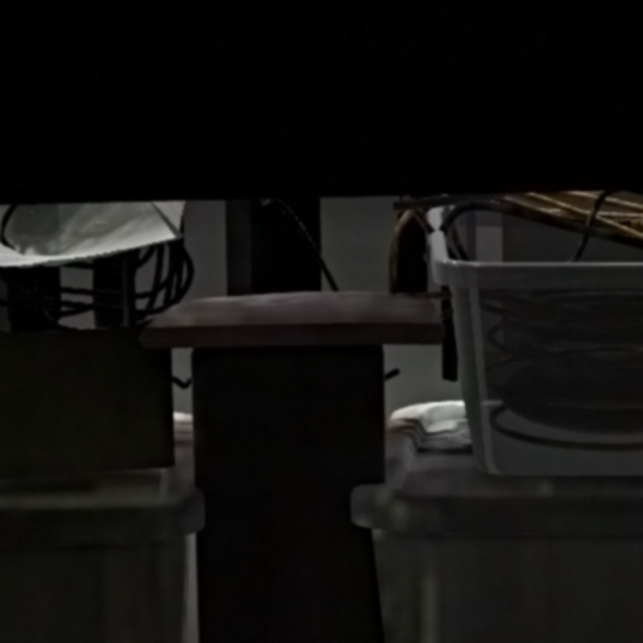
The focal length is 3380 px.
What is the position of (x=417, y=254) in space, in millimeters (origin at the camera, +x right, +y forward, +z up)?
(78, 2742, 54)

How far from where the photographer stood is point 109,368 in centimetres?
224.7

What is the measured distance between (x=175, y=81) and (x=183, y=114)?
1.8 cm

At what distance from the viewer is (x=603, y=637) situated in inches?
84.70

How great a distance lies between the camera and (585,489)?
7.246ft

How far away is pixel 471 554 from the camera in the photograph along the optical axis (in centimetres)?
214.8

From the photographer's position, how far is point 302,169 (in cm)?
180.2

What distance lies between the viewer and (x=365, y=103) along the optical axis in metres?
1.799

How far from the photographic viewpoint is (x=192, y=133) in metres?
1.797

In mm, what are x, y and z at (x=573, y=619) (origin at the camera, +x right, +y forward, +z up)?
(160, 2151, -190)

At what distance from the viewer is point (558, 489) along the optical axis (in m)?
2.211

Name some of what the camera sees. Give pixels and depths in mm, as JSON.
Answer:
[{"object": "dark carton", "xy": [0, 392], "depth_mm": 2226}, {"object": "dark rectangular panel", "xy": [259, 548], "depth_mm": 2192}]
